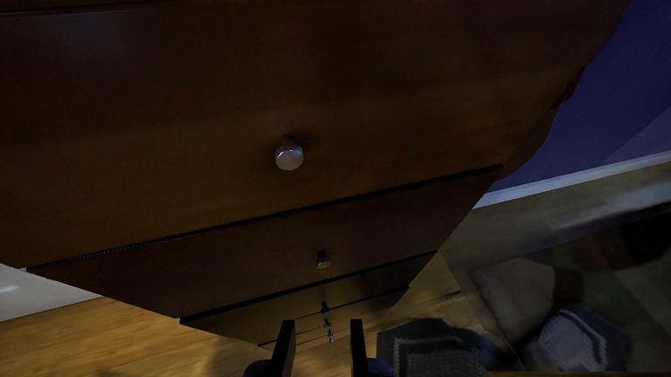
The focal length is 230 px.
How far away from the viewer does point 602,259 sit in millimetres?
1129

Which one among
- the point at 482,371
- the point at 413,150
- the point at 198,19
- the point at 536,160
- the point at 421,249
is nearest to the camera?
the point at 198,19

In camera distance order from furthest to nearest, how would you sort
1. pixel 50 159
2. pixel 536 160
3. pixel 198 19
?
pixel 536 160 > pixel 50 159 > pixel 198 19

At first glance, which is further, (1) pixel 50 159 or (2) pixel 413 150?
(2) pixel 413 150

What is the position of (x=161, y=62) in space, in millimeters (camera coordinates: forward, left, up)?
(82, 61, 44)

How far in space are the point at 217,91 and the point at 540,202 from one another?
1.758 m

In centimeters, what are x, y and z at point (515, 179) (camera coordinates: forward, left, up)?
(122.4, -94.9, 4.8)

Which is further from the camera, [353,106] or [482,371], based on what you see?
[482,371]

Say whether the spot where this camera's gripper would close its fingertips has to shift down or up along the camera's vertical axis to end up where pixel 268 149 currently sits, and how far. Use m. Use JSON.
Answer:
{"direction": "up", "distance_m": 0.111}

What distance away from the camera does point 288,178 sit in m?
0.143

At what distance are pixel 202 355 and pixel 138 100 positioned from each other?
115.6 cm

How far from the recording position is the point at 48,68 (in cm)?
7.5

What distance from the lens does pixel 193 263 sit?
0.190 metres

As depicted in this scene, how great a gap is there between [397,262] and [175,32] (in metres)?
0.328

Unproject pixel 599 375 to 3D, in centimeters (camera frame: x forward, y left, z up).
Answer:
(43.8, -49.7, -35.2)

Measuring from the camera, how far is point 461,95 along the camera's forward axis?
12.9 centimetres

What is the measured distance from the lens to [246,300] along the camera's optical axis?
0.299m

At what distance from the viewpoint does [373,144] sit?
140mm

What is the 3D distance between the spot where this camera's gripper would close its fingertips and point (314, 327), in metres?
0.491

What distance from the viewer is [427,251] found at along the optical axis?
0.331 m

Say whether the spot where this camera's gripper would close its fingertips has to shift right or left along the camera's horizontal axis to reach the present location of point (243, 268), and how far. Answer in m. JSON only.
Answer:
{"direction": "left", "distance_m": 0.079}

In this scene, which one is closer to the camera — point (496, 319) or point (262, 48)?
point (262, 48)

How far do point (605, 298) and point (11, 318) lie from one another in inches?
99.87

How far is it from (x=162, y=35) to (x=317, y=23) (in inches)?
2.05

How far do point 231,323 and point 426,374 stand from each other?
2.754 ft

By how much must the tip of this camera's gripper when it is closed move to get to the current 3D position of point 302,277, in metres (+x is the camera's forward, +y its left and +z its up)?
(0.137, 0.032, -0.018)

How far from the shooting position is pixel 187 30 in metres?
0.077
